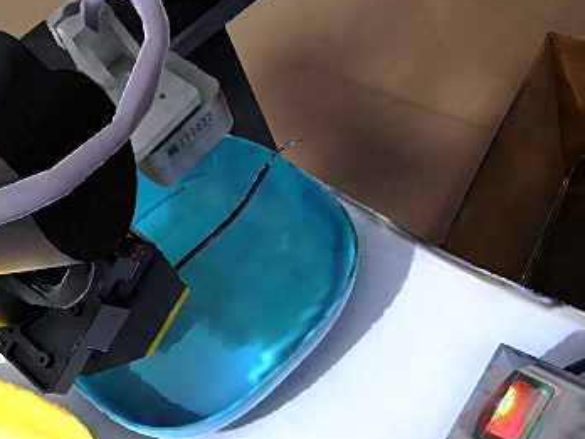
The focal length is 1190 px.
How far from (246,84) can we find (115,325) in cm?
34.2

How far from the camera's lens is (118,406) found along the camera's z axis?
0.538 meters

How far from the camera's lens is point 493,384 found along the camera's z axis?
46.5 cm

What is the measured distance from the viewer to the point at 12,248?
333 mm

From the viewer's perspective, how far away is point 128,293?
0.451 metres

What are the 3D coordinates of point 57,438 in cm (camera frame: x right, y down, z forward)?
(-10.7, 10.0, 53.6)

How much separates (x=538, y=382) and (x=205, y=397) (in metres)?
0.155

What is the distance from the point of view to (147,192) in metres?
0.596

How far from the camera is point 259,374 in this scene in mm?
539

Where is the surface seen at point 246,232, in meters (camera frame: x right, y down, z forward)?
(-0.023, 0.007, 0.584)

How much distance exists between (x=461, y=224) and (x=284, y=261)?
0.318 m

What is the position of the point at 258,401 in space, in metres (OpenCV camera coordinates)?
(-0.015, 0.078, 0.513)

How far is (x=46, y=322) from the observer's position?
0.446 metres

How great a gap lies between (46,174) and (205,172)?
0.985ft

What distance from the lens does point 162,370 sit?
552 mm

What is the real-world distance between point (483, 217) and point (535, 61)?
0.414ft

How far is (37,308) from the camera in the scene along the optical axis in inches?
17.39
